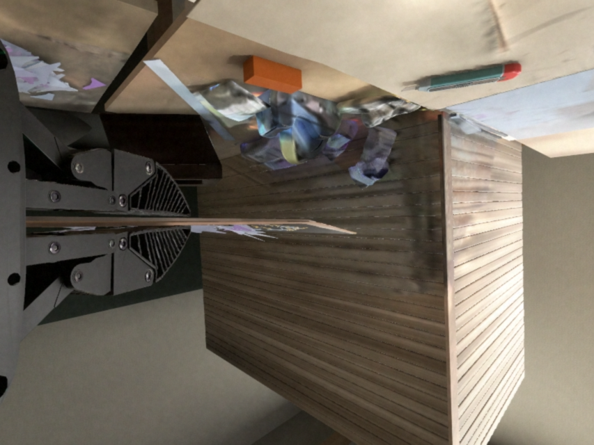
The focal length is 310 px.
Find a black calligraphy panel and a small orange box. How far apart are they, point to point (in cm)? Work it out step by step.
Black calligraphy panel: pixel (325, 228), depth ≈ 35.5 cm
Small orange box: pixel (276, 78), depth ≈ 47.0 cm
Offset in the image plane ≈ 23.7 cm
Depth offset = 47.0 - 35.5 = 11.5 cm
Straight-line distance = √(offset in the image plane² + depth offset²) = √(23.7² + 11.5²) = 26.3 cm
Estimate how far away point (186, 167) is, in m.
0.664
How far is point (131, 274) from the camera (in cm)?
13.0
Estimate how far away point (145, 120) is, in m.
0.675
